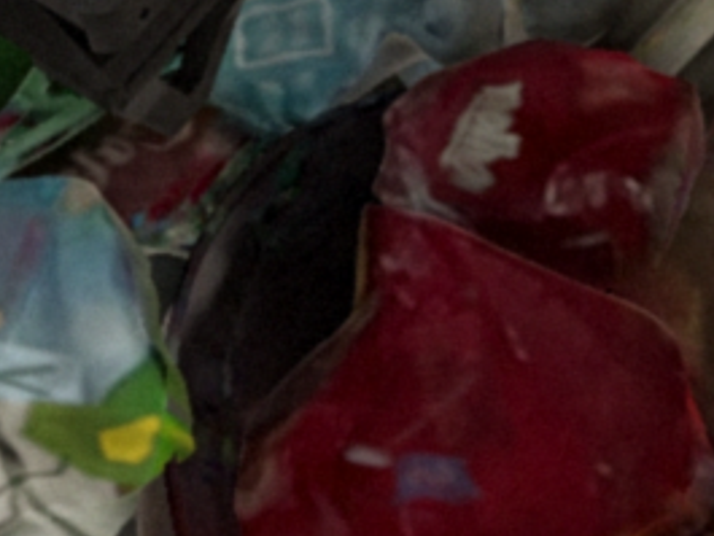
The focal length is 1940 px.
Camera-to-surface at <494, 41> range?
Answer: It's about 0.621 metres away.
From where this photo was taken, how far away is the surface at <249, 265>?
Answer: That's 0.650 metres.
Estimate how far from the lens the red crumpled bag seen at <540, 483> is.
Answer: 0.554 metres from the camera.
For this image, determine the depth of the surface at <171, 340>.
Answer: Depth: 0.562 metres.
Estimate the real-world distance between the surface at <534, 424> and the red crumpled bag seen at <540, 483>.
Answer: Best guess: 0.017 metres.
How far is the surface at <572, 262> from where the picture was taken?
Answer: Depth: 0.602 metres.
